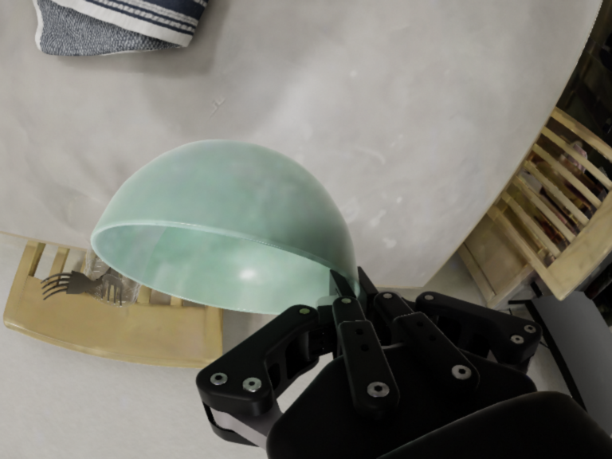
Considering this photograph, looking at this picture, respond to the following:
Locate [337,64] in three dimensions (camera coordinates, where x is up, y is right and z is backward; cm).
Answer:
(17.4, 3.3, -27.1)

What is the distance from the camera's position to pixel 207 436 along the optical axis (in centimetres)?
40.4

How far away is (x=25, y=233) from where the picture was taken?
0.335 meters

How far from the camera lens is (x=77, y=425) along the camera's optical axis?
0.304 m

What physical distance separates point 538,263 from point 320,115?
30.24 inches

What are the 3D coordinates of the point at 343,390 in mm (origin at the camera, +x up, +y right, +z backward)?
(-46, 11, -73)

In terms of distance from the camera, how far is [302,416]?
0.065 meters

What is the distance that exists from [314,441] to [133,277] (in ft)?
0.546

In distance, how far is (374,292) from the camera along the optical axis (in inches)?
5.19

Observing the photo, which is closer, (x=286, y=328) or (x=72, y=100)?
(x=286, y=328)

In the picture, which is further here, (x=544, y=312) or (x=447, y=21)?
(x=544, y=312)

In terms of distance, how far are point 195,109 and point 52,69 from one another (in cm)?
18.9

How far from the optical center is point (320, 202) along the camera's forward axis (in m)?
0.119

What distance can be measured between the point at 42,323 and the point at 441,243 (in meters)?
0.732

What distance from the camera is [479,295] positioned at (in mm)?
1099

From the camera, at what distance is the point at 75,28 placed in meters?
0.164

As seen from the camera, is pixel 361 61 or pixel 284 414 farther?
pixel 361 61
